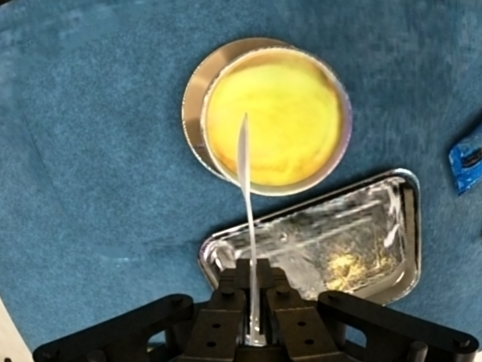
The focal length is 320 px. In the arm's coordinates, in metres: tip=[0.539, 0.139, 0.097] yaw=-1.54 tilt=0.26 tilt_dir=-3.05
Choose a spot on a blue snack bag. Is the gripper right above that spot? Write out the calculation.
Blue snack bag: at (469, 166)
Where the gripper would land: (245, 180)
Offset right in the picture ≈ 0.260 m
Offset up in the picture ≈ -0.003 m
Picture right, in the arm's axes = (cos(yaw), sin(yaw)) = (cos(-1.54), sin(-1.54)) = (0.031, -1.000)
Picture up, in the arm's axes = (-sin(yaw), cos(yaw)) = (1.000, 0.031)
Move = offset right × picture right + offset up × picture up = 0.260 × (0.031, -1.000) + (-0.003) × (1.000, 0.031) = (0.005, -0.260) m
Target = tip + move = (0.539, 0.139) + (0.005, -0.260) = (0.544, -0.121) m
Length of the move = √(0.005² + (-0.260)²) = 0.260 m
Lined up (within 0.02 m)? 0.260 ≥ 0.02, so no
